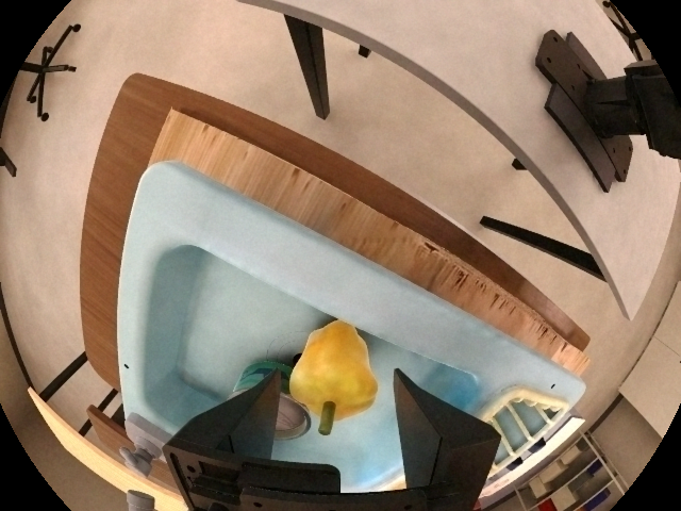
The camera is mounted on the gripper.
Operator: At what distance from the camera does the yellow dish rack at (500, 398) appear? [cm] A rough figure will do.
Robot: Approximately 12 cm
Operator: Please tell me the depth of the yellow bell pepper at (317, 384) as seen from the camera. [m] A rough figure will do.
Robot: Approximately 0.12 m
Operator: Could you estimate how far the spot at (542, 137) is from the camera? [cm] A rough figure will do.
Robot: Approximately 17 cm
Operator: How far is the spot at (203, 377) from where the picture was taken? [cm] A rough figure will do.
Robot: Approximately 19 cm
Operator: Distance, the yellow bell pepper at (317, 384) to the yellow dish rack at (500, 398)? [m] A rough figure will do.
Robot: Approximately 0.12 m
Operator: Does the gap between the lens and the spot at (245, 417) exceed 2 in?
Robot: Yes
